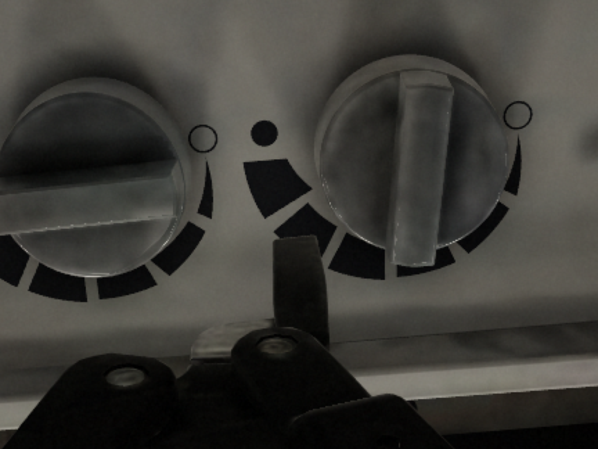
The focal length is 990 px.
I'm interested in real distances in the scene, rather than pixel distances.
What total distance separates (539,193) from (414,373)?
0.167 feet

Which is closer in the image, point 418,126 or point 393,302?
point 418,126

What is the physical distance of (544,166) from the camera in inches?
8.94

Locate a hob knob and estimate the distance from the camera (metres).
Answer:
[118, 148], 0.208 metres

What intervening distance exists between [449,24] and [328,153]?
0.04 m

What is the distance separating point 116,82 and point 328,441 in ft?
0.44

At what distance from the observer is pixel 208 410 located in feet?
0.39

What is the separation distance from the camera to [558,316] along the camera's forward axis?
24.1cm

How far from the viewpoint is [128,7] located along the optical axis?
0.21m

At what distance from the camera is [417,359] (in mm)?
231

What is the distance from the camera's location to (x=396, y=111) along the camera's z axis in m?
0.21

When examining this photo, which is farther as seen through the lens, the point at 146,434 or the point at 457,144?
the point at 457,144

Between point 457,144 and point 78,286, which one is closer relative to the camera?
point 457,144

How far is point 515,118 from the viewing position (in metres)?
0.22

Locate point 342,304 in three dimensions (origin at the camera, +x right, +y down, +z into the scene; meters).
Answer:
(0.011, 0.019, 0.237)

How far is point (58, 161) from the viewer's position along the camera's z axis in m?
0.21

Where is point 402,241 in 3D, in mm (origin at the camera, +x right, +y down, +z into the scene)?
(22, 4, 207)

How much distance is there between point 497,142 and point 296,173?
46mm
